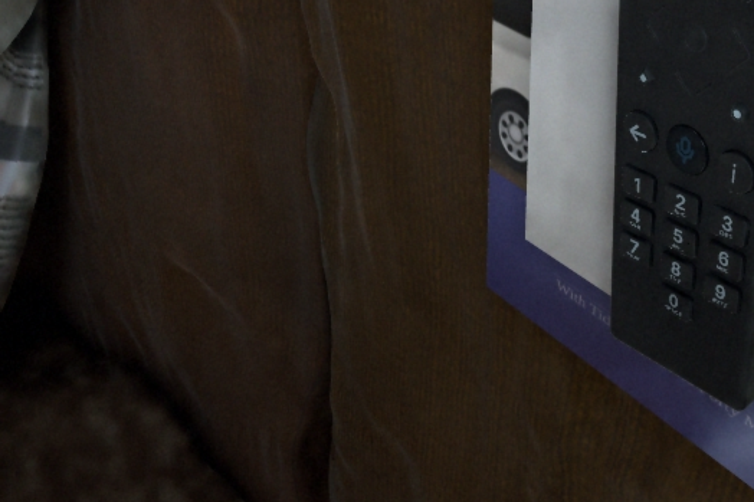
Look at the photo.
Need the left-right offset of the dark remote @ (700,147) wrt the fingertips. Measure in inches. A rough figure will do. For the dark remote @ (700,147): 2 inches to the right.
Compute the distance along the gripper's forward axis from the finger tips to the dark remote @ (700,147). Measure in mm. Around 113 millimeters forward.
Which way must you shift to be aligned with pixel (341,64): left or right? Left, I think.
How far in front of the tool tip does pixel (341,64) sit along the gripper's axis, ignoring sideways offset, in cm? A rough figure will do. Close to 29 centimeters.
